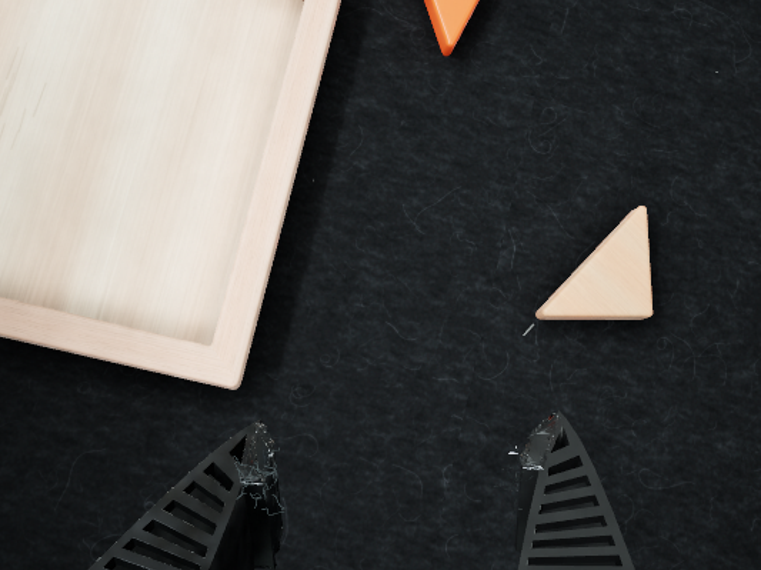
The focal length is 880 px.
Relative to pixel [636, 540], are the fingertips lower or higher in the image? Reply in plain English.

The fingertips are higher in the image.

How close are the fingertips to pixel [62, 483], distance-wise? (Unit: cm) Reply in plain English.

The gap between the jaw tips and pixel [62, 483] is about 12.5 cm.

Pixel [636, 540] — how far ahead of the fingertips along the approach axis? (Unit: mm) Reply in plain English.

The approach depth from the fingertips to pixel [636, 540] is about 69 mm.

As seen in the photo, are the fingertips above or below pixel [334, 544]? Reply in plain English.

The fingertips appear above pixel [334, 544] in the photo.

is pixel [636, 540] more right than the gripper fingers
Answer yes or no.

yes

